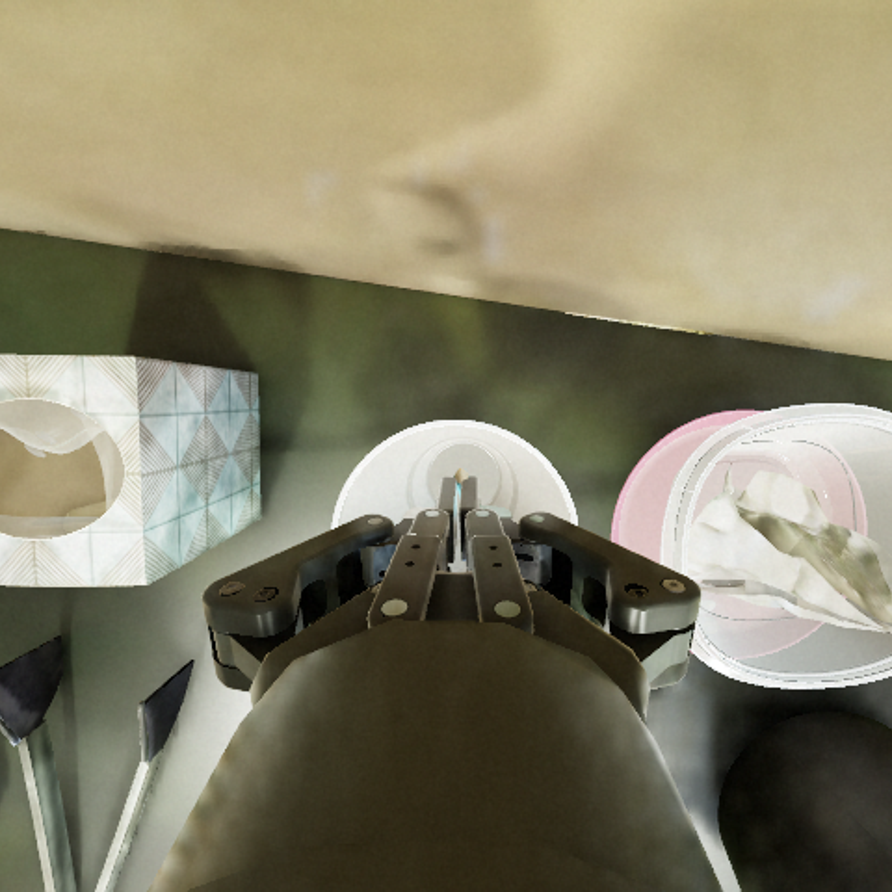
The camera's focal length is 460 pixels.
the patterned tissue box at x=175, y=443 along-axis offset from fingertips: 5cm.
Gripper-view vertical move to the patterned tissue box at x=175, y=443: Up.
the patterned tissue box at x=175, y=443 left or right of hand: Left.
